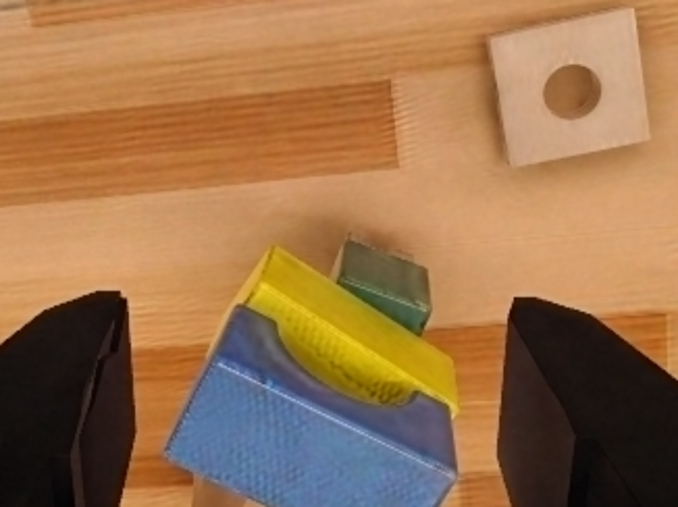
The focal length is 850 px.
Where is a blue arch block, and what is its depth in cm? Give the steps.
Pixel: (265, 412)
Edges: (197, 378), (444, 499)
Size in pixels = sqrt((444 - 197)^2 + (499 - 378)^2) = 275 px
Physical size ≈ 6.1 cm
Depth = focal length * physical size / size in pixels = 850 * 6.1 / 275 = 18.9 cm
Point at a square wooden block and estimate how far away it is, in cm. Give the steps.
Pixel: (523, 77)
Edges: (495, 101), (642, 71)
Size in pixels = sqrt((642 - 495)^2 + (101 - 71)^2) = 150 px
Physical size ≈ 4.5 cm
Depth = focal length * physical size / size in pixels = 850 * 4.5 / 150 = 25.5 cm
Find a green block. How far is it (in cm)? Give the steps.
Pixel: (410, 283)
Edges: (337, 259), (432, 307)
Size in pixels = sqrt((432 - 337)^2 + (307 - 259)^2) = 106 px
Physical size ≈ 3.2 cm
Depth = focal length * physical size / size in pixels = 850 * 3.2 / 106 = 25.7 cm
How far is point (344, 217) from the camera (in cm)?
29.3
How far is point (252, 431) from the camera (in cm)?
18.9
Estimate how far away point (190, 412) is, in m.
0.189
